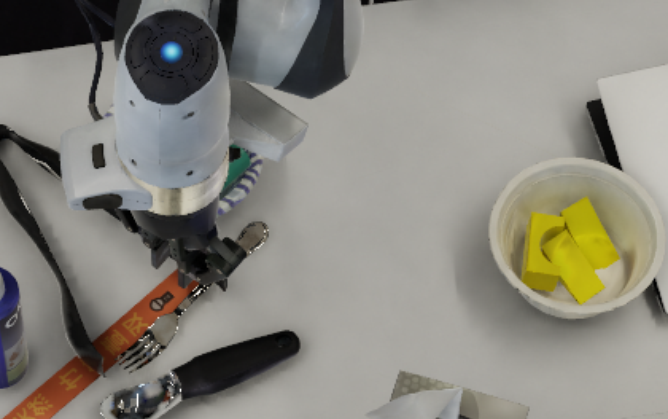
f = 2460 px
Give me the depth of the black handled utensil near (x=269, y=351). 2.11m
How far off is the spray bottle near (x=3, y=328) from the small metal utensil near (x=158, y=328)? 0.17m
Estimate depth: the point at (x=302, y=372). 2.13m
